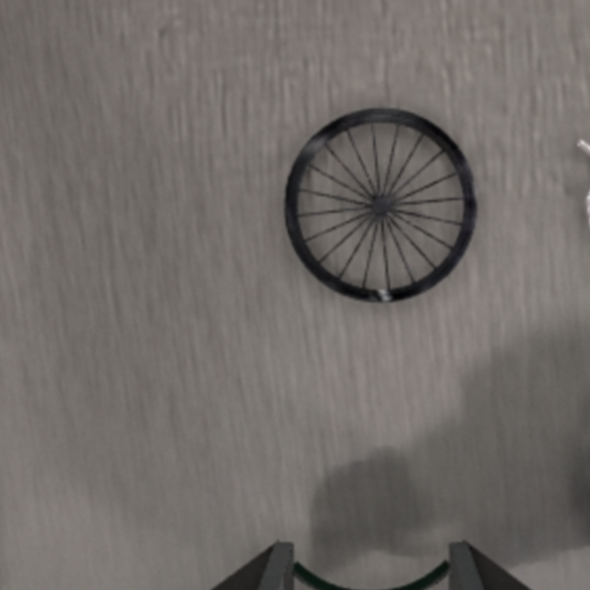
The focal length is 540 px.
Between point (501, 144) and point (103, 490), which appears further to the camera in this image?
point (103, 490)

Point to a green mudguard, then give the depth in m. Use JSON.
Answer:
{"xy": [432, 578], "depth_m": 0.175}

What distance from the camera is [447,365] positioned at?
0.19m

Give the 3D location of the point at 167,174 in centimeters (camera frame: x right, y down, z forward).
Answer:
(-4.4, -4.3, 20.5)

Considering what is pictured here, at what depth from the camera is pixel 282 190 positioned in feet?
0.66

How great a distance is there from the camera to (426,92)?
19.1 cm

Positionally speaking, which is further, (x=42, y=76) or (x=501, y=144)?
(x=42, y=76)

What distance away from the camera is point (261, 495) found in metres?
0.20

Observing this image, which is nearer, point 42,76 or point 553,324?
point 553,324

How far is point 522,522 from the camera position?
0.19m

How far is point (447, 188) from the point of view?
0.626 ft

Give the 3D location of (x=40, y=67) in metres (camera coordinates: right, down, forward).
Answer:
(-0.087, -0.079, 0.211)

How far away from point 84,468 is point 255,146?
0.444ft

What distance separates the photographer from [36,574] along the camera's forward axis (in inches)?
8.54

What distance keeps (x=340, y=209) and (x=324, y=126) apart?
0.101 feet

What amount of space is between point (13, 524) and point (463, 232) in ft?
0.66

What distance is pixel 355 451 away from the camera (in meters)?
0.20

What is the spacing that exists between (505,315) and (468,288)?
0.02 m
